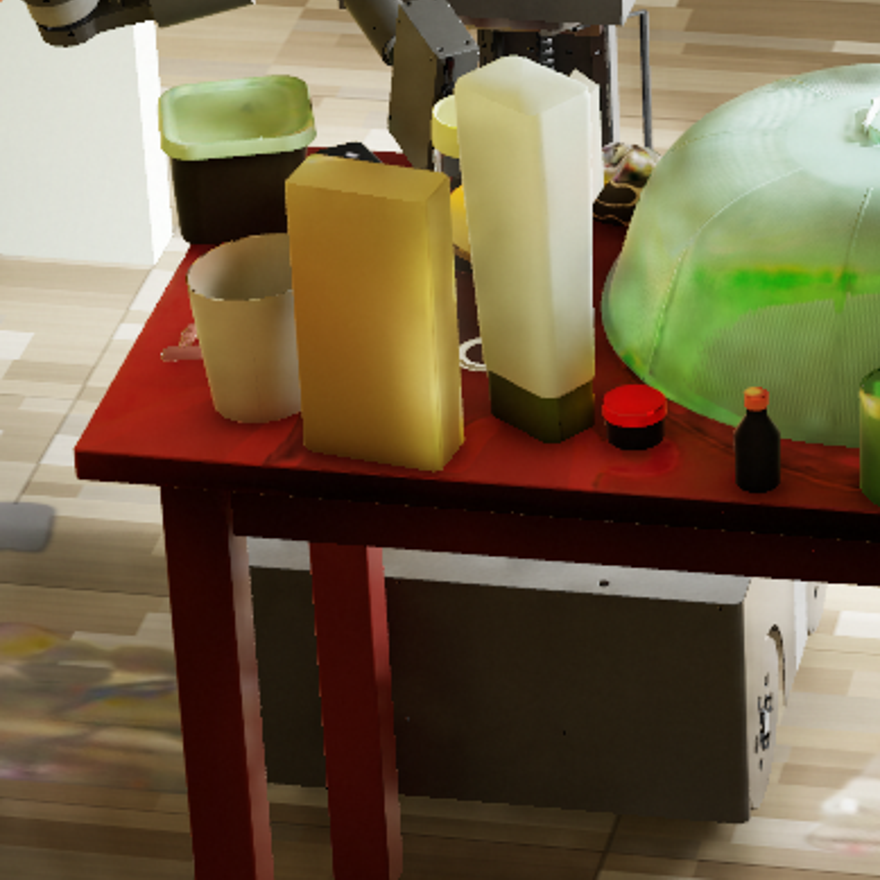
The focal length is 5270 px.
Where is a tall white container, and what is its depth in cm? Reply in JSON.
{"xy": [501, 111], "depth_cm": 445.4}
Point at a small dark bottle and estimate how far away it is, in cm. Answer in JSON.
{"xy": [756, 451], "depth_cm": 450.0}
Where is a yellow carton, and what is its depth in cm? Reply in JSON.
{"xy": [378, 333], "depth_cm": 451.3}
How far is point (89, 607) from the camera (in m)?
5.902
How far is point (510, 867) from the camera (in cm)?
544.5
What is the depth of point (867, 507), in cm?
449.8
